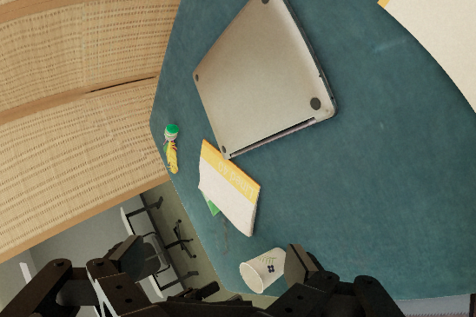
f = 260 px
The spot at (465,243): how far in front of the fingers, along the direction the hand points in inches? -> 1.2 inches.
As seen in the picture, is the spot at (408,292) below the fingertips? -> Yes.
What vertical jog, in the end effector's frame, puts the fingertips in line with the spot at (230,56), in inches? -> 8.4 inches up.
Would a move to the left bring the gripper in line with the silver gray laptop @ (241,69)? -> No.
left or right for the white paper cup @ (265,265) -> Right.
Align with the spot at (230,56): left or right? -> Right.
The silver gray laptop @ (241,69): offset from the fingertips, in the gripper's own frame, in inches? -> 1.3 inches to the right, 7.2 inches up and 10.8 inches forward.
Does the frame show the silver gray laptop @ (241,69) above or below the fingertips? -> Above.
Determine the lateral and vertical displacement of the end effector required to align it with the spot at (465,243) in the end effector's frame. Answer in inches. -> 10.5 inches to the right and 1.1 inches down.
